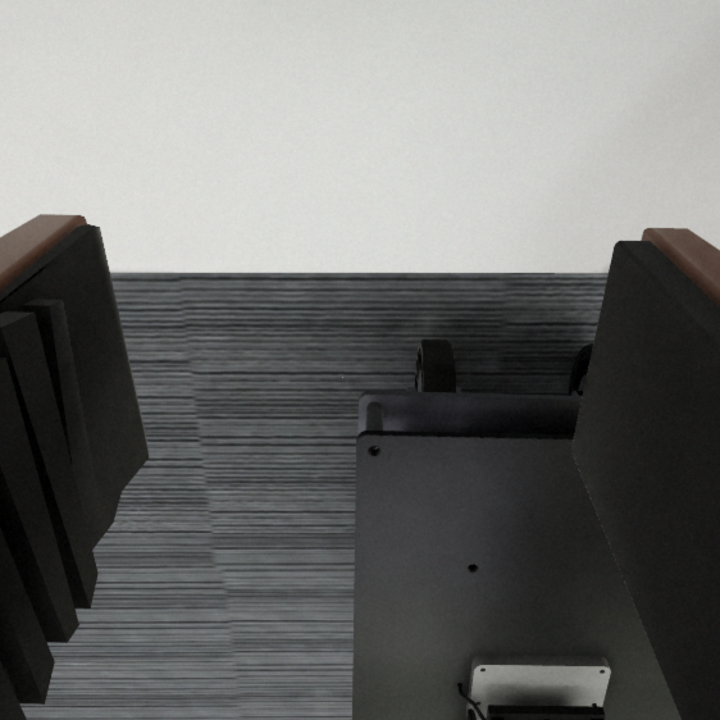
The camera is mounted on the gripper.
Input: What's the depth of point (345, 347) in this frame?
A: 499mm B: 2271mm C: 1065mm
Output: C: 1065mm
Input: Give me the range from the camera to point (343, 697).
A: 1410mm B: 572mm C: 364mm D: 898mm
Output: A: 1410mm
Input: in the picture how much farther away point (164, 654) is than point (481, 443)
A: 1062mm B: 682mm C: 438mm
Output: B: 682mm
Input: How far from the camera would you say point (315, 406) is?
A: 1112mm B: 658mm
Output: A: 1112mm
